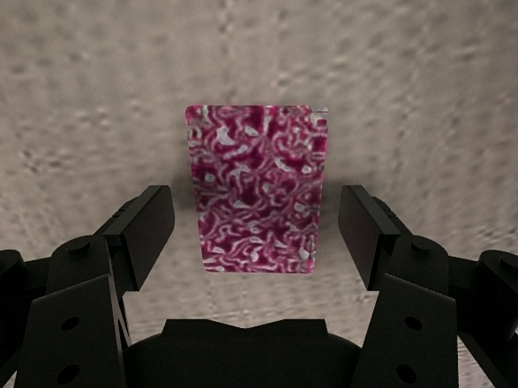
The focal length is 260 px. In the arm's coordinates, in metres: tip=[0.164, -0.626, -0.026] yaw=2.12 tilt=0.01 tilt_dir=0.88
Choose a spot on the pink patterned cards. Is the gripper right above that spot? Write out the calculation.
Pink patterned cards: at (281, 155)
Where the gripper would land: (256, 196)
Error right in the picture ≈ 0.011 m
Error up in the picture ≈ 0.019 m
Picture right, in the arm's axes = (cos(yaw), sin(yaw)) = (cos(2.12), sin(2.12)) = (-0.522, 0.853)
Picture up, in the arm's axes = (-sin(yaw), cos(yaw)) = (-0.853, -0.522)
Move = error right * picture right + error up * picture up = 0.011 * (-0.522, 0.853) + 0.019 * (-0.853, -0.522) = (-0.022, -0.001) m
New position = tip + move = (0.164, -0.626) + (-0.022, -0.001) = (0.142, -0.627) m
Length of the move = sqrt((-0.022)^2 + (-0.001)^2) = 0.022 m
Lined up (within 0.02 m)? 0.022 >= 0.02, so no
